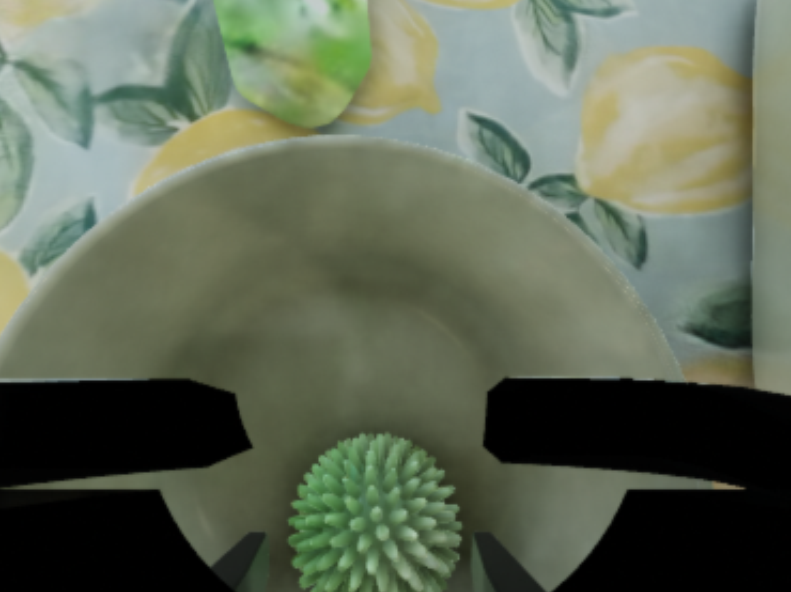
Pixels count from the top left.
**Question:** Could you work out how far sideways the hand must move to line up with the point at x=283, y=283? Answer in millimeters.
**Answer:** 30 mm to the left.

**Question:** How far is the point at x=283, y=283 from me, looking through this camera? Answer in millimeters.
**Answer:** Around 153 mm.

